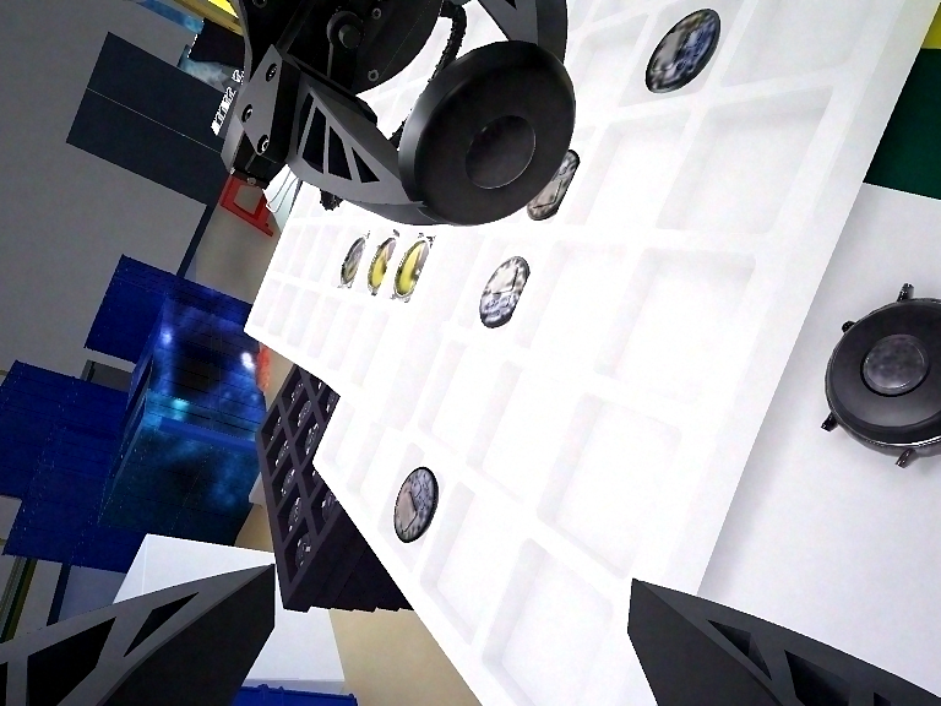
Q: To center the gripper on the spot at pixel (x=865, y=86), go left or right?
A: right
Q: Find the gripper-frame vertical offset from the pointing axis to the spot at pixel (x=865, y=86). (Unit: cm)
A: 12.8 centimetres up
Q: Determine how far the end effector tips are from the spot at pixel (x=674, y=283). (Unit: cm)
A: about 24.0 centimetres
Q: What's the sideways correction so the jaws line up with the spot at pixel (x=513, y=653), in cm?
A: 2.9 centimetres to the right
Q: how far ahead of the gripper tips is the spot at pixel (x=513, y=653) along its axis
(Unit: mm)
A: about 192 millimetres
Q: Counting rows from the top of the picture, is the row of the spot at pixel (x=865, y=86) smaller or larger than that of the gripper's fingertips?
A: smaller
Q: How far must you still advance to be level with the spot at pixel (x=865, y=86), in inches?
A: about 6.3 inches
